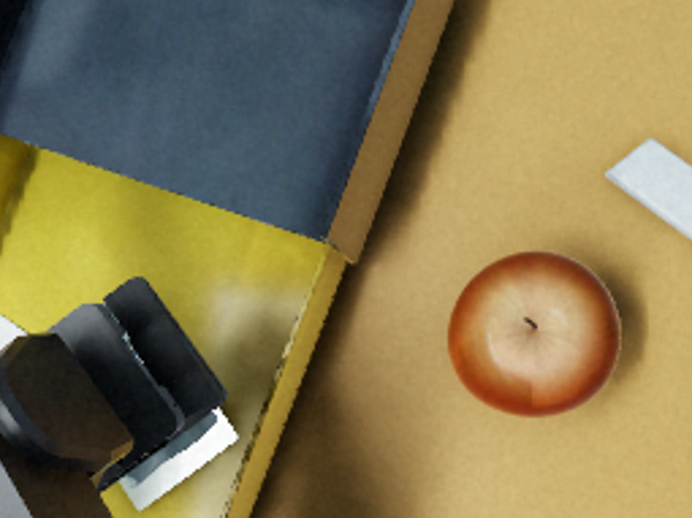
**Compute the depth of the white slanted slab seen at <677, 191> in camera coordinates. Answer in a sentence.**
I'd say 0.554 metres.

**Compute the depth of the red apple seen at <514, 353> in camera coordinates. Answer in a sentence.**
I'd say 0.493 metres.

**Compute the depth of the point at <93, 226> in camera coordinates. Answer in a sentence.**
I'd say 0.607 metres.

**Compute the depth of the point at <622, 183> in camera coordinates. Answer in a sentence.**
I'd say 0.560 metres.

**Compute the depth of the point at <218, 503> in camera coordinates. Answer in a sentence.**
I'd say 0.572 metres.

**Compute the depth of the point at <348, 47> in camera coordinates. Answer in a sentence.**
I'd say 0.541 metres.

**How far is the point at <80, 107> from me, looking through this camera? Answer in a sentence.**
It's about 0.562 metres away.

